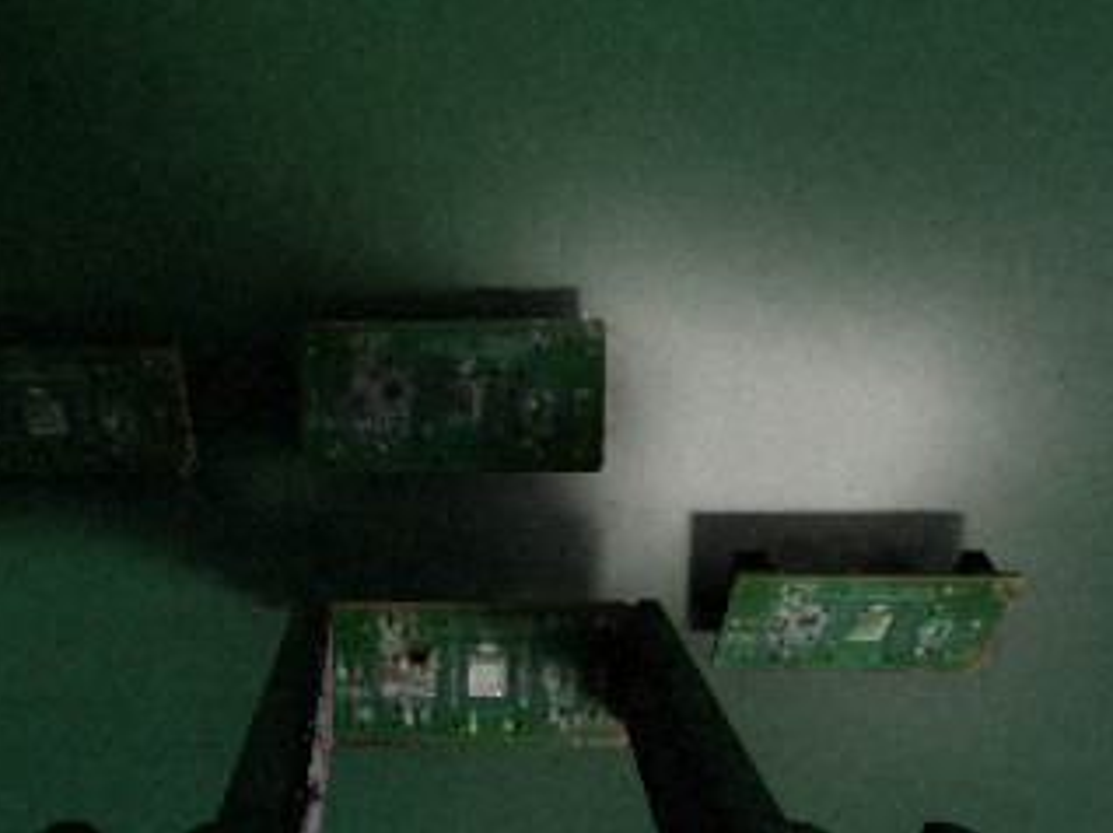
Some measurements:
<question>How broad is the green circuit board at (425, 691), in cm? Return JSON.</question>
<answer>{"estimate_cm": 2.8}</answer>
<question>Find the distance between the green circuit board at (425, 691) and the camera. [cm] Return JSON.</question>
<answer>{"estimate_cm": 19.1}</answer>
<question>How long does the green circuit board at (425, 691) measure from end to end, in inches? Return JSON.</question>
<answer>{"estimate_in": 2.2}</answer>
